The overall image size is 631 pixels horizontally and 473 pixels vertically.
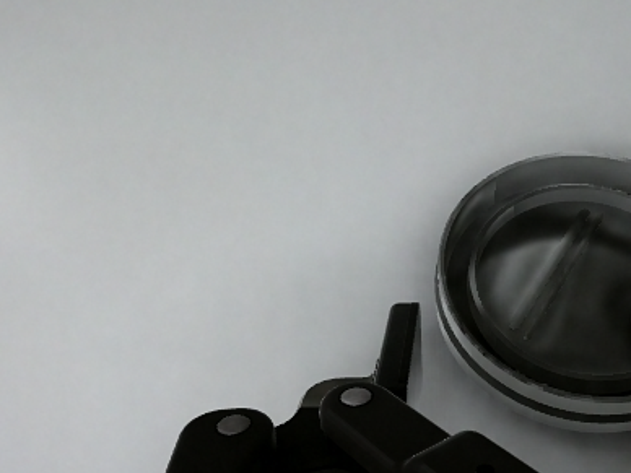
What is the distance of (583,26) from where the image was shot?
0.27m

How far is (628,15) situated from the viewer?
267mm

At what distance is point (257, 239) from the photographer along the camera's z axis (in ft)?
0.74

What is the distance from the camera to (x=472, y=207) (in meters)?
0.20

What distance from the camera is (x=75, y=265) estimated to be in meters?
0.23

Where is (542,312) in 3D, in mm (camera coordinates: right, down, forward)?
(60, 20, 183)

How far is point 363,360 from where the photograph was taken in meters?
0.19

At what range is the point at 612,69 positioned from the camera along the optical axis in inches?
9.84

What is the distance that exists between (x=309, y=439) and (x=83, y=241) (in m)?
0.14

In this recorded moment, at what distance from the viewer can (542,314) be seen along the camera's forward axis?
183mm

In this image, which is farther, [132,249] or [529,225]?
[132,249]

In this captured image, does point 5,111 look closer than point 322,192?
No

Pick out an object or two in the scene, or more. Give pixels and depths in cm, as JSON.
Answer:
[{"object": "dark grey lid", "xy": [563, 283], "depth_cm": 18.8}]

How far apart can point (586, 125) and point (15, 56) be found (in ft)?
0.70

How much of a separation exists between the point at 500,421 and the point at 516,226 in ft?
0.19

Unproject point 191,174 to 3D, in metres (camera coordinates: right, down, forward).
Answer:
(-0.040, -0.020, 0.246)

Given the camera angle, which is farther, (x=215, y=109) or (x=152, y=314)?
(x=215, y=109)

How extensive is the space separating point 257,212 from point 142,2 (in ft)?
0.42
